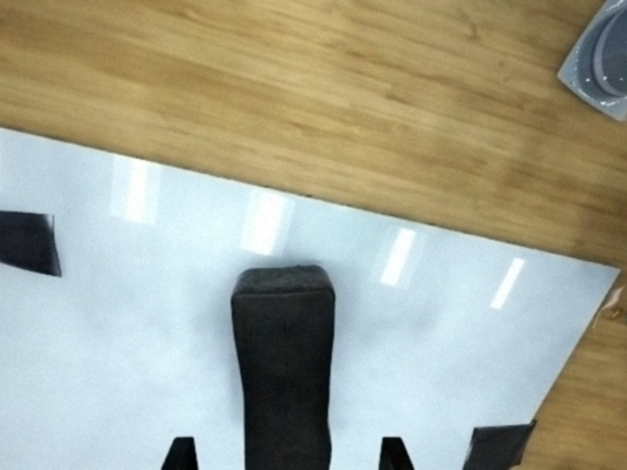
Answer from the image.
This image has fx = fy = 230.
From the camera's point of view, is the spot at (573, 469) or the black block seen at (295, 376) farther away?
The spot at (573, 469).
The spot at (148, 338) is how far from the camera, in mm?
Its depth is about 136mm.
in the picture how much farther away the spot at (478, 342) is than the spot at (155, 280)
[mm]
Close to 32mm.
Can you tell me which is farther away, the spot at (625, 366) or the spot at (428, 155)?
I think the spot at (625, 366).
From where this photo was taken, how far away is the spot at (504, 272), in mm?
I'd say 149mm.
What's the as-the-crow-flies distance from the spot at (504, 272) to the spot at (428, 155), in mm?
Roughly 83mm in a straight line.
